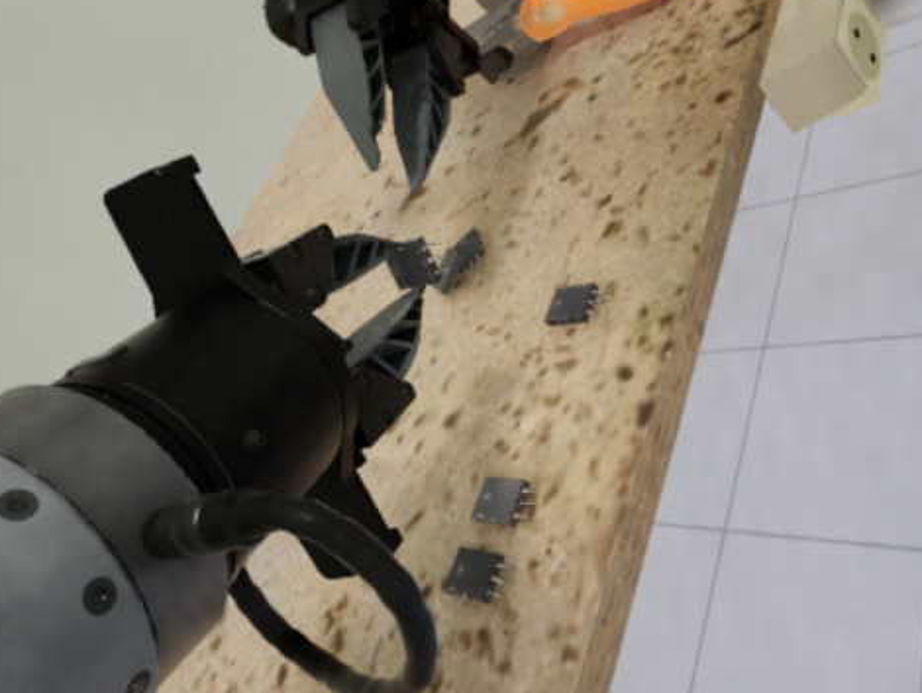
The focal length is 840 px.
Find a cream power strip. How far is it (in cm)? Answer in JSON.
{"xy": [803, 57], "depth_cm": 41.3}
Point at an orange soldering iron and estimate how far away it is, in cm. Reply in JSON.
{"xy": [558, 8], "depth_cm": 54.8}
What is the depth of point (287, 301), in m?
0.246
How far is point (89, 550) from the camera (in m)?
0.161
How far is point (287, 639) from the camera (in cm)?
23.5
